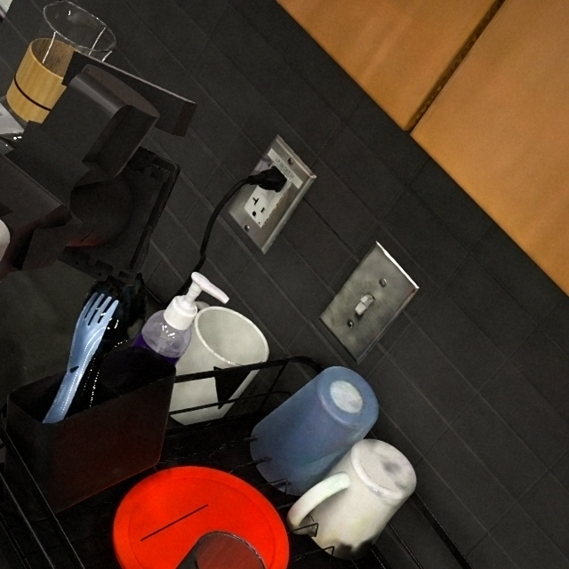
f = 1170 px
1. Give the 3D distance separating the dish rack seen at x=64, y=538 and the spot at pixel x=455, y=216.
18.8 in
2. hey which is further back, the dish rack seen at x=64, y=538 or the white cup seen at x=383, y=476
the white cup
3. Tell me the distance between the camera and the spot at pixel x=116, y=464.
39.6 in
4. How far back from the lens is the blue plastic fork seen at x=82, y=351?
39.2 in
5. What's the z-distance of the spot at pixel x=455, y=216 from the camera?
43.8 in
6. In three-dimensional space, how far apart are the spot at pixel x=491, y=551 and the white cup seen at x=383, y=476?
5.4 in
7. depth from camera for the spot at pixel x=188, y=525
40.9 in
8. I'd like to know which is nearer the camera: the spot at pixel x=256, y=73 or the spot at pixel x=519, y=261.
the spot at pixel x=519, y=261
